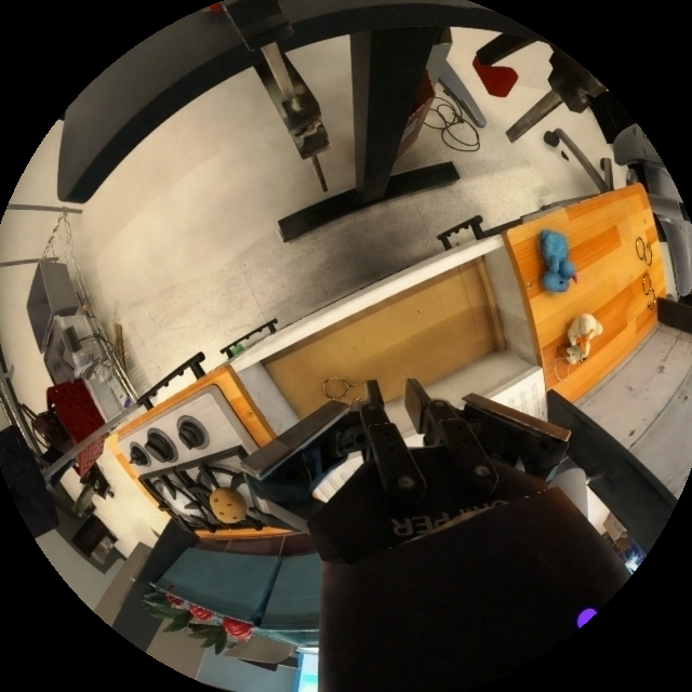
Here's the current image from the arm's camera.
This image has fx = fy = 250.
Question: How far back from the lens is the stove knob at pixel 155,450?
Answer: Looks like 25 cm.

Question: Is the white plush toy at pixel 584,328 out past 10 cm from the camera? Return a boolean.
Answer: True

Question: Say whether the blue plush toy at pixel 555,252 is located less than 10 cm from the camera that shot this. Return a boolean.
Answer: False

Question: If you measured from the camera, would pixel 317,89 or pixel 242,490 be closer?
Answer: Pixel 242,490, I think.

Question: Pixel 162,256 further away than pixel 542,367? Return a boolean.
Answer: True

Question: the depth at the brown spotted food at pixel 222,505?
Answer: That's 24 cm.

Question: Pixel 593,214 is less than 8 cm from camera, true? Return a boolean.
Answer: False

